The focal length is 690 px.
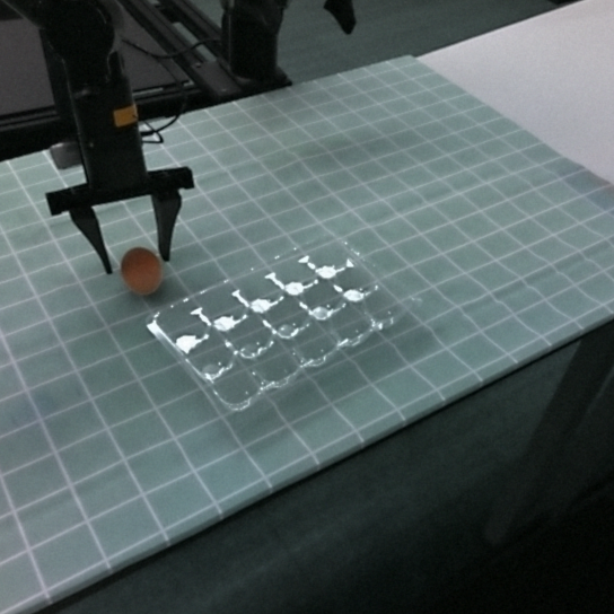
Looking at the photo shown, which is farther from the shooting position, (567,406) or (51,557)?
(567,406)

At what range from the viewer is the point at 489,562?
1241mm

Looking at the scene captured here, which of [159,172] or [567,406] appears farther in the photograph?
[567,406]

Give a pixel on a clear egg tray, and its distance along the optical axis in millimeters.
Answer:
(277, 335), 658 millimeters

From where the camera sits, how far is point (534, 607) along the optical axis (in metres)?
1.267

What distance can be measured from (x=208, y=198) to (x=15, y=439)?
1.276 feet

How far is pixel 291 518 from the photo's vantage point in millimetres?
1367

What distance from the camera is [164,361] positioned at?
2.186 feet

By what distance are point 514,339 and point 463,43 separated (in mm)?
717

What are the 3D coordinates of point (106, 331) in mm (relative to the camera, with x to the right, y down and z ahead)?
(-202, 25, 689)

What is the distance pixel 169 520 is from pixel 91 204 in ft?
1.067

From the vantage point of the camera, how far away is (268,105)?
40.49 inches

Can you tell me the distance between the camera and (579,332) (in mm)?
729

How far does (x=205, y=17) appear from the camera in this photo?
4.141ft

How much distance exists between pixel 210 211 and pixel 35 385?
0.310 metres

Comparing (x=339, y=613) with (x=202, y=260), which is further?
(x=339, y=613)

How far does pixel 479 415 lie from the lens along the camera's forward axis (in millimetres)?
1582

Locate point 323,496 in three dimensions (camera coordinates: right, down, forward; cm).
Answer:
(3.3, 39.1, 140.8)

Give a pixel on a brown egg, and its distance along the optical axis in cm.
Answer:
[139,270], 70.0 cm
